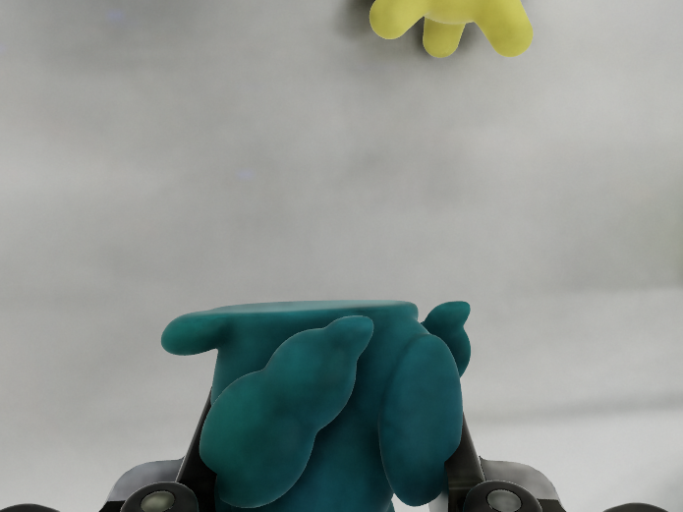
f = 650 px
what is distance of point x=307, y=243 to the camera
approx. 0.256 m
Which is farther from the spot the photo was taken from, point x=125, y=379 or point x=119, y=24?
point x=125, y=379
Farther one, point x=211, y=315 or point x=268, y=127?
point x=268, y=127
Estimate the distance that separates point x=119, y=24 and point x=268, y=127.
approx. 0.063 m
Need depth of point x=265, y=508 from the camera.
approx. 0.118 m
